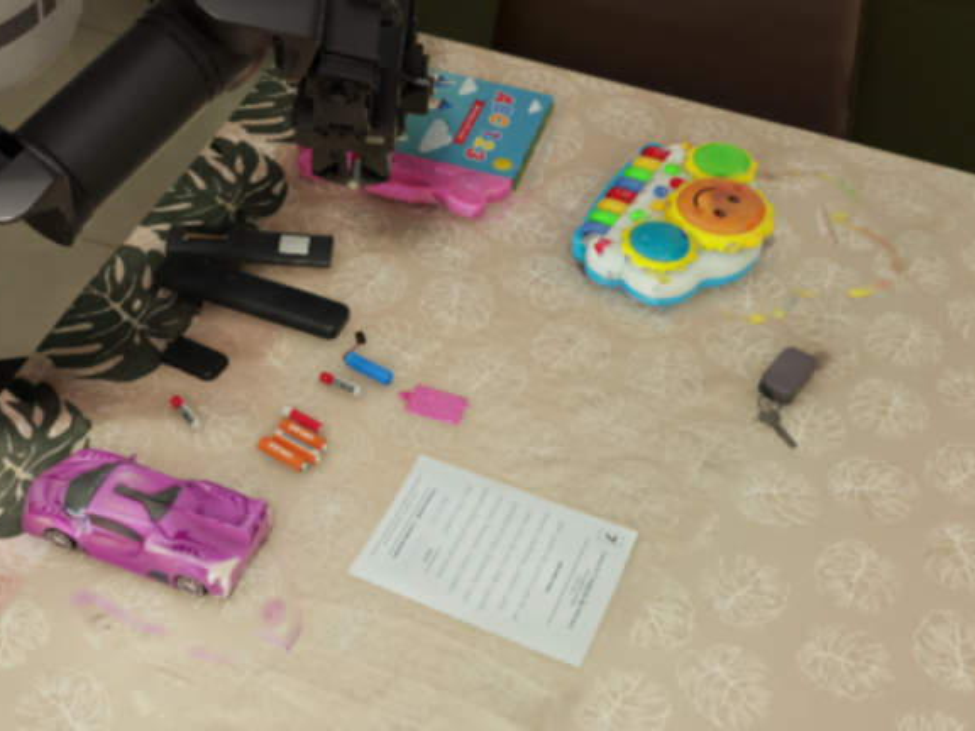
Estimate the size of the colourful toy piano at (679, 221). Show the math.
True size: about 18.1 cm
Endpoints: (614, 177), (749, 269)
Size in the image = sqrt((749 - 614)^2 + (269 - 177)^2) = 163 px
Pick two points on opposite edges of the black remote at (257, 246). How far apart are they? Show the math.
True size: about 17.4 cm
Endpoints: (165, 238), (331, 253)
Size in the image = sqrt((331 - 165)^2 + (253 - 238)^2) = 167 px
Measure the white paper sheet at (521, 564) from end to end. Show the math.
True size: about 21.3 cm
Endpoints: (387, 510), (609, 600)
Size in the image = sqrt((609 - 387)^2 + (600 - 510)^2) = 240 px
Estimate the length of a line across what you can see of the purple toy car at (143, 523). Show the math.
True size: about 8.9 cm
Endpoints: (127, 570), (162, 472)
Size in the image = sqrt((162 - 127)^2 + (570 - 472)^2) = 104 px
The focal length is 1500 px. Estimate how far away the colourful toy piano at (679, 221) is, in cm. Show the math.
Depth = focal length * true size / size in the image = 1500 * 18.1 / 163 = 166.6 cm
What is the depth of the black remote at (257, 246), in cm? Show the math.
Depth = focal length * true size / size in the image = 1500 * 17.4 / 167 = 156.3 cm
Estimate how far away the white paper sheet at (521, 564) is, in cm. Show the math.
Depth = focal length * true size / size in the image = 1500 * 21.3 / 240 = 133.1 cm
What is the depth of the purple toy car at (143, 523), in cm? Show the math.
Depth = focal length * true size / size in the image = 1500 * 8.9 / 104 = 128.4 cm
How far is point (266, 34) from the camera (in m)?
1.023
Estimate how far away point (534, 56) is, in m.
2.062
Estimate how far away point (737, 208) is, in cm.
156.3
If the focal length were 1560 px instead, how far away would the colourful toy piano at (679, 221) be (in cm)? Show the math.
Depth = focal length * true size / size in the image = 1560 * 18.1 / 163 = 173.2 cm
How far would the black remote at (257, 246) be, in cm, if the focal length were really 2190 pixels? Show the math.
Depth = focal length * true size / size in the image = 2190 * 17.4 / 167 = 228.2 cm
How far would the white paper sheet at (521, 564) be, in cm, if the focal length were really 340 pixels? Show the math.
Depth = focal length * true size / size in the image = 340 * 21.3 / 240 = 30.2 cm
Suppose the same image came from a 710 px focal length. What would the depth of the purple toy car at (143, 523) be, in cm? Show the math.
Depth = focal length * true size / size in the image = 710 * 8.9 / 104 = 60.8 cm
